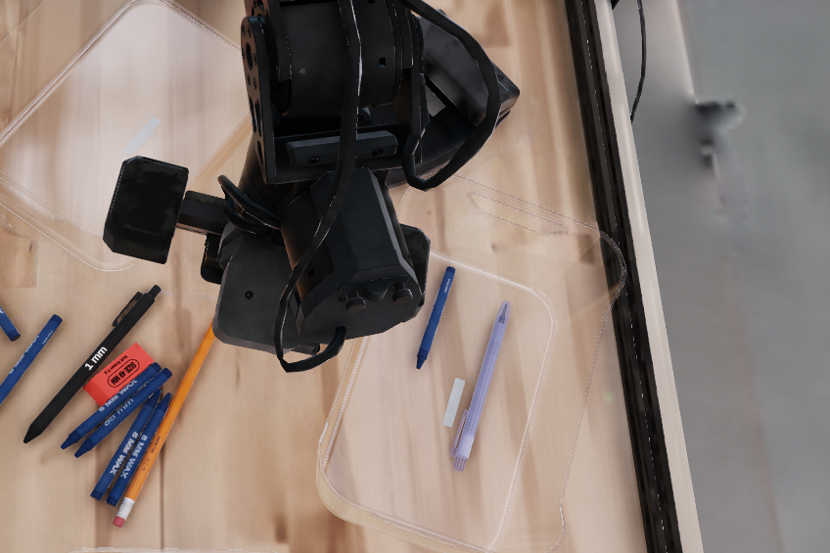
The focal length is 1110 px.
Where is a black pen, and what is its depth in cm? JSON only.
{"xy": [107, 346], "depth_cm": 79.3}
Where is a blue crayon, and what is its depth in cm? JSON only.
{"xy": [132, 405], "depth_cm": 78.5}
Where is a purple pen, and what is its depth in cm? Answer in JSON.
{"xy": [494, 342], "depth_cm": 85.4}
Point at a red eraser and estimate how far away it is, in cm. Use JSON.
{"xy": [115, 375], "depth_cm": 79.0}
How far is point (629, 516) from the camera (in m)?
0.843
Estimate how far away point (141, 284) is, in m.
0.825
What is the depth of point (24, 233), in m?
0.820
